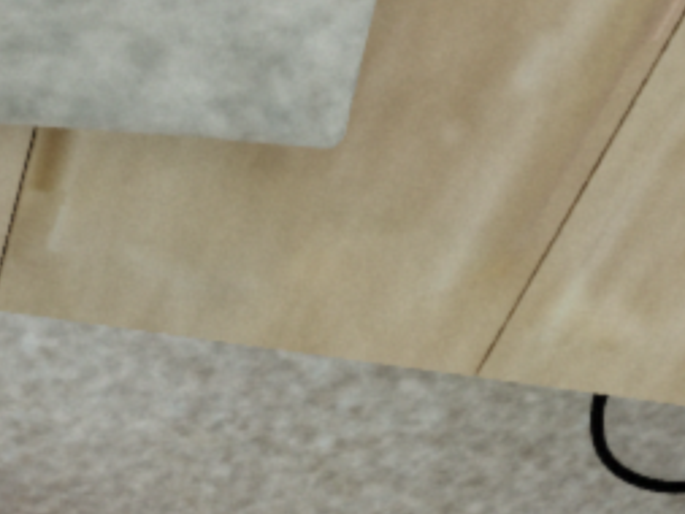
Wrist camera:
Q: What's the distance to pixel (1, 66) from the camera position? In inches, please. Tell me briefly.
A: Approximately 12.3 in.
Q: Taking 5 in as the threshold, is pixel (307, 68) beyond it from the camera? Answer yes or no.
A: Yes.
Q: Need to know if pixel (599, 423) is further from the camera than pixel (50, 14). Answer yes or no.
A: Yes.
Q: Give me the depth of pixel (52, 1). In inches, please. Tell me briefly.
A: Estimated at 11.8 in.
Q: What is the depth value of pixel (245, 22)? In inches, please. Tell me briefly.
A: It's roughly 12.2 in from the lens.
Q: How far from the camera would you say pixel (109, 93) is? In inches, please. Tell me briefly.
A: Around 12.6 in.
